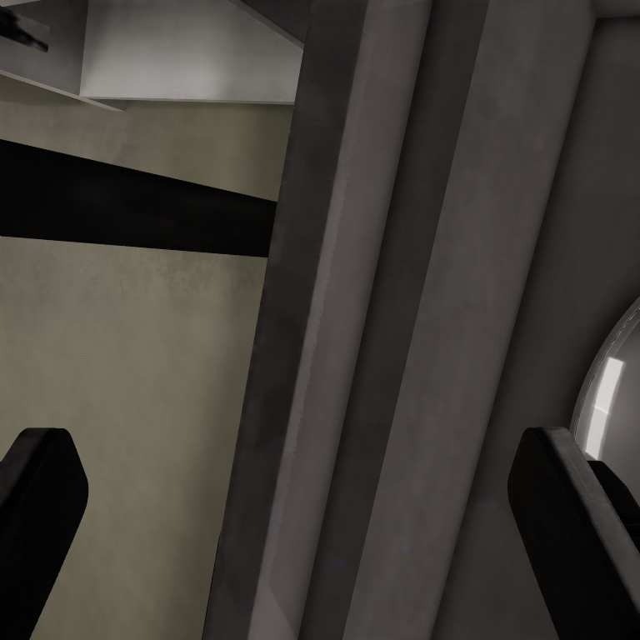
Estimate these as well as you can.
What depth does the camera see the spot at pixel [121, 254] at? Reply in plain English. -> The depth is 1.30 m.
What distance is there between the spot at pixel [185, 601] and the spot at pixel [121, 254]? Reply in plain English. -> My estimate is 0.87 m.
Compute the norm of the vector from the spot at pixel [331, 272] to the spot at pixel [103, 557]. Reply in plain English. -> About 1.57 m.
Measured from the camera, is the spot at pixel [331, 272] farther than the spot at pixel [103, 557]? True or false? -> false
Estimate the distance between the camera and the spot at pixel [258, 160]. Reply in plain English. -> 1.03 m or so.
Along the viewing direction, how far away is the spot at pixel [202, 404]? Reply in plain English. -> Close to 1.15 m.
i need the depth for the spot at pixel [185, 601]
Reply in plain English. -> Approximately 1.22 m.
